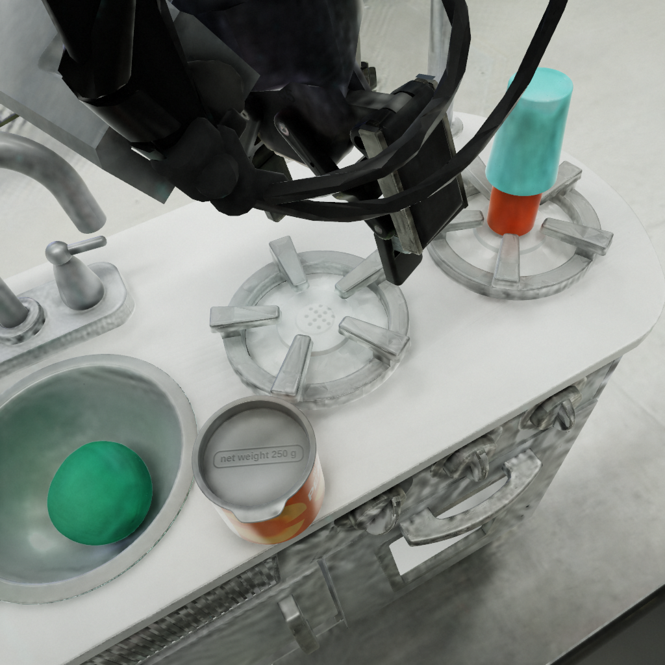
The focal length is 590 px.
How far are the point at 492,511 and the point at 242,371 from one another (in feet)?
0.719

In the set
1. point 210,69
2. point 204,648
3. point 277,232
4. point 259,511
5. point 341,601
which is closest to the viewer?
point 210,69

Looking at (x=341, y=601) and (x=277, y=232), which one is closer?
(x=277, y=232)

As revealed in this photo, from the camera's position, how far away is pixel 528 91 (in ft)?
1.186

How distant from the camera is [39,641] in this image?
320 millimetres

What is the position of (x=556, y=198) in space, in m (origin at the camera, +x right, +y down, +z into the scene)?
(0.179, -0.107, 0.474)

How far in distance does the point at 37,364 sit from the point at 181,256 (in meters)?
0.134

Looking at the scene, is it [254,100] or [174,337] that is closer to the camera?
[254,100]

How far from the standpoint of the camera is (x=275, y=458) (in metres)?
0.317

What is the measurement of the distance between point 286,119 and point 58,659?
297mm

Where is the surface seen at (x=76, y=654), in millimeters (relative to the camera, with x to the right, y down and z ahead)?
(-135, 171, 314)

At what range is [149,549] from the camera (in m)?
0.341

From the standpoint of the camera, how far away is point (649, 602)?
79 mm

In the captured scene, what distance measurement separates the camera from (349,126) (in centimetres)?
22.9

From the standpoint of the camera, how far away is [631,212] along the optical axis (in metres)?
0.465

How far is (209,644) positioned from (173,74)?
1.388ft

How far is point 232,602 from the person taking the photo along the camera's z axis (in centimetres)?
38.0

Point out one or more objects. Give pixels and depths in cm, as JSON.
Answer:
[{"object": "faucet handle", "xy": [75, 272], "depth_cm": 41.3}, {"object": "stove knob", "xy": [561, 419], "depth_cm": 41.9}]
